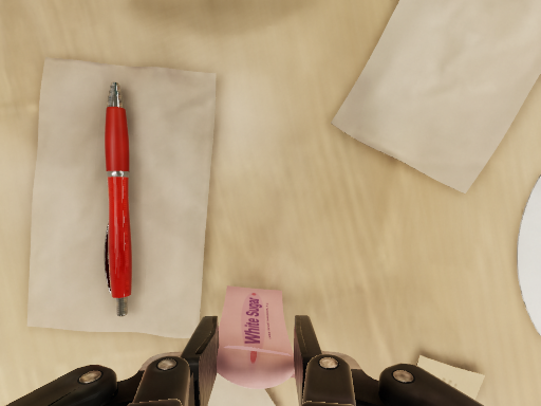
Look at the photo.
Left or right of the gripper: the red pen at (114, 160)? -> left
For the red pen, give the up-or-down offset from the gripper's boresight in the wrist image. [cm] -> 7.9 up
